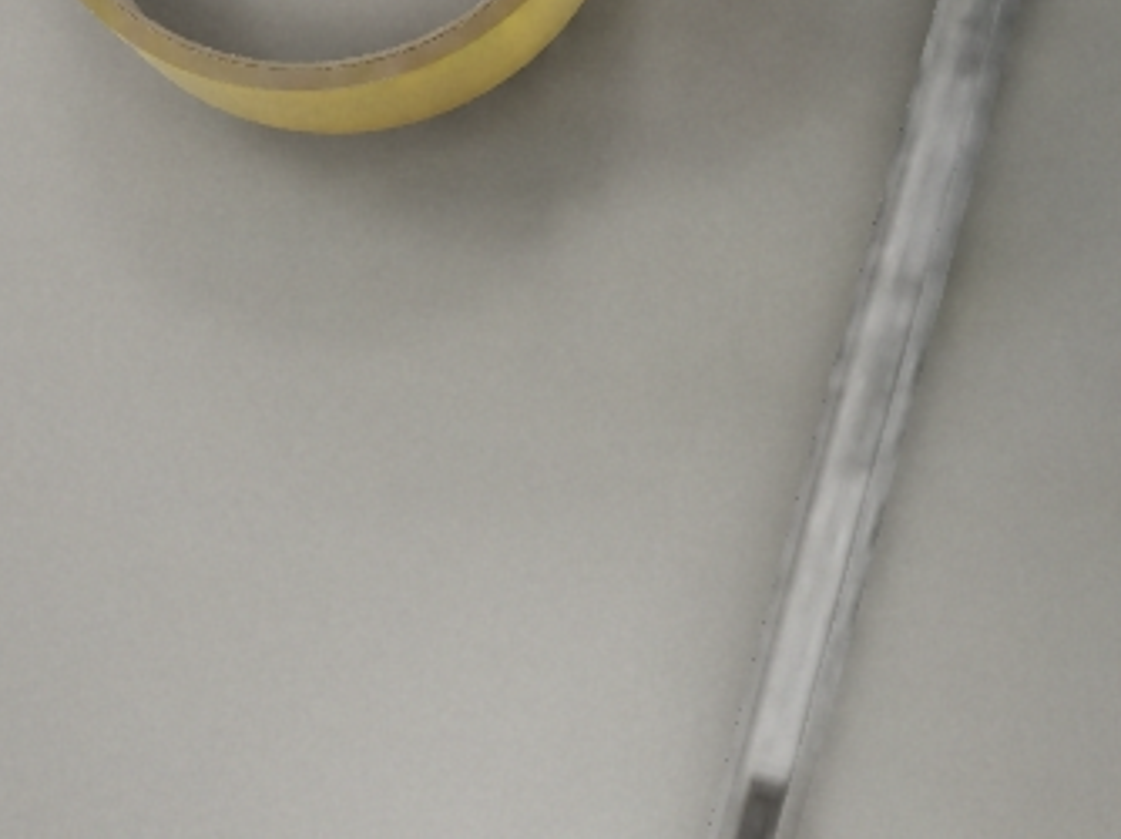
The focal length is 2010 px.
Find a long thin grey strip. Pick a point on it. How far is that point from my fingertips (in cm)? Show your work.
Where the fingertips would meet: pixel (500, 651), depth ≈ 11.2 cm
Long thin grey strip: pixel (750, 773), depth ≈ 28.3 cm
Forward = object depth - fingertip depth = 28.3 - 11.2 = 17.1 cm
Right of the fingertips ≈ 2.7 cm
Down from the fingertips ≈ 5.6 cm
Distance = √(forward² + right² + down²) = √(17.1² + 2.7² + 5.6²) = 18.2 cm
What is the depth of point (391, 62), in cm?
27.9
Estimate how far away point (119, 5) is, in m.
0.283
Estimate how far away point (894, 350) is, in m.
0.291
